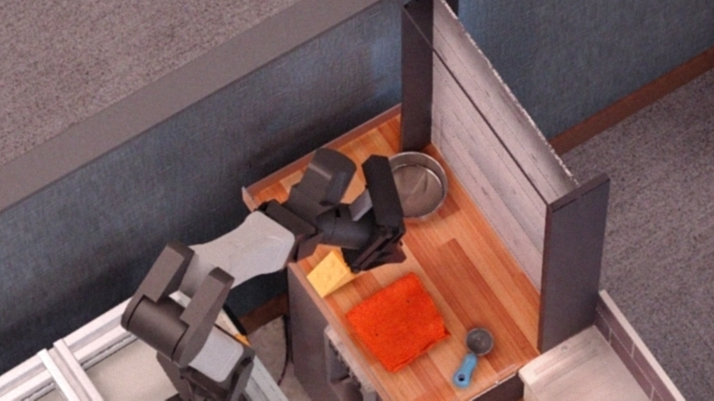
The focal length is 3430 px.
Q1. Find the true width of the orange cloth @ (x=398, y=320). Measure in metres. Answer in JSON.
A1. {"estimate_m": 0.11}

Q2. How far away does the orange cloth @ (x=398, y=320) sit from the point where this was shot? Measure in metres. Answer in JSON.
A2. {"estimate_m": 4.52}

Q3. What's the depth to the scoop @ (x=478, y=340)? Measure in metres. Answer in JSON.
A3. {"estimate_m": 4.50}

